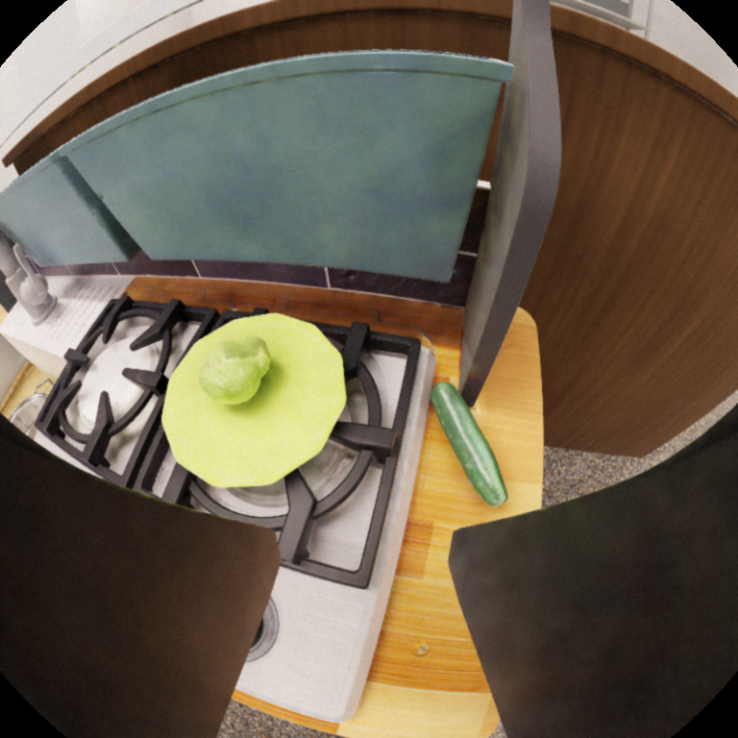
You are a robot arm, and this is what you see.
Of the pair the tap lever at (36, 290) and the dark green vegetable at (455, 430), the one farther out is the tap lever.
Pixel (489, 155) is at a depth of 24 cm.
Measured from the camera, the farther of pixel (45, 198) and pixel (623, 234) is pixel (623, 234).
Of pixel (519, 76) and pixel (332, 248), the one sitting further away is pixel (332, 248).
